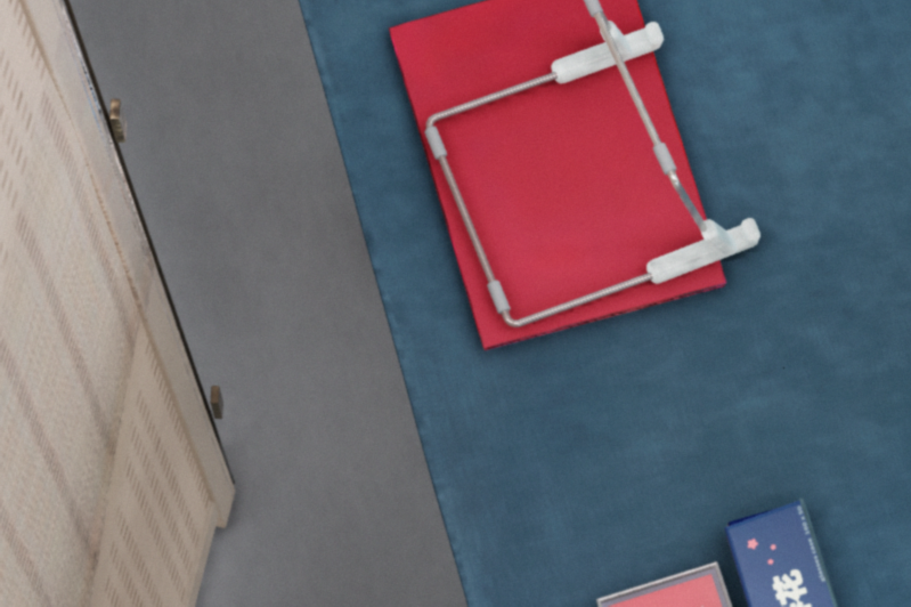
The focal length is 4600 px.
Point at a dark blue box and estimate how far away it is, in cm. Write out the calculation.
Location: (772, 557)
Opposite edges: (740, 578), (820, 552)
Span in the image = sqrt((820 - 740)^2 + (578 - 552)^2) = 84 px
True span ≈ 5.2 cm
Distance from the camera = focal length * true span / span in the image = 4600 * 5.2 / 84 = 284.8 cm
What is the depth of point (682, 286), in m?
2.877
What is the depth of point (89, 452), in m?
3.001
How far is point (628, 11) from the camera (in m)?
2.939
